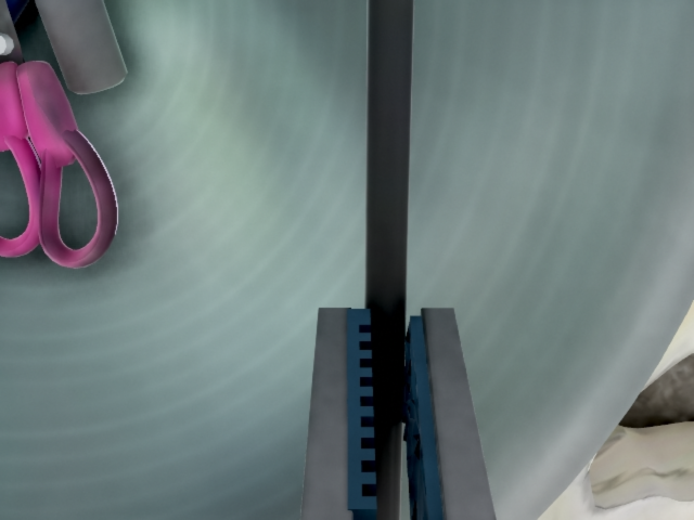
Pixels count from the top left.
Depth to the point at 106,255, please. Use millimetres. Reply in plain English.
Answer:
The point at 106,255 sits about 262 mm away.
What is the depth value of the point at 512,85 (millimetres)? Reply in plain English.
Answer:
Roughly 204 mm from the viewpoint.
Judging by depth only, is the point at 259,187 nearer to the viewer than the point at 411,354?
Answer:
No
